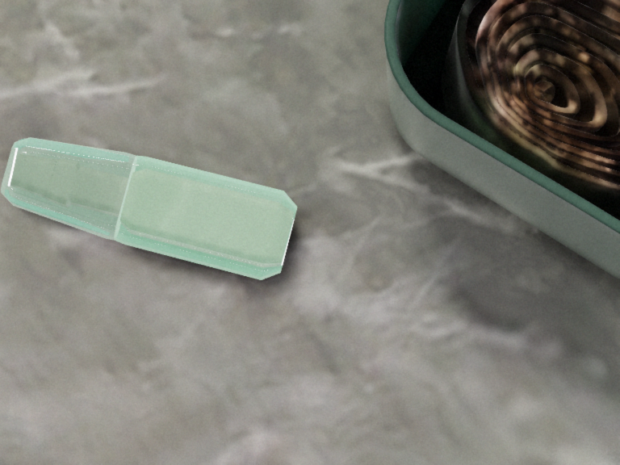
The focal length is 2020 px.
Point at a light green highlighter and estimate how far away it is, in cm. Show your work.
Location: (160, 205)
Endpoints: (123, 197), (288, 239)
Apparent size = √((288 - 123)² + (239 - 197)²) = 170 px
Real size ≈ 4.9 cm
Distance = focal length · real size / apparent size = 2020 · 4.9 / 170 = 58.2 cm
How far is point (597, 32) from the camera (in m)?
0.540
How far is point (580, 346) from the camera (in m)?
0.597
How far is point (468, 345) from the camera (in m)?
0.596
